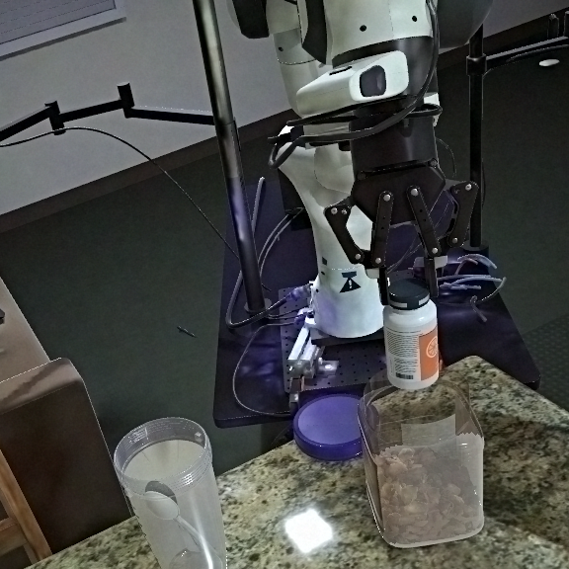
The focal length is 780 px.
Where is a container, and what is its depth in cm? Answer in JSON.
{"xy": [442, 455], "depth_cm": 78.1}
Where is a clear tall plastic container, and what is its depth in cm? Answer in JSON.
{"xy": [153, 449], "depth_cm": 85.3}
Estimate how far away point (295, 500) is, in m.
0.961
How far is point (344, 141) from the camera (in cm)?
78.1
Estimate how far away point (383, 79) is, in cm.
64.9
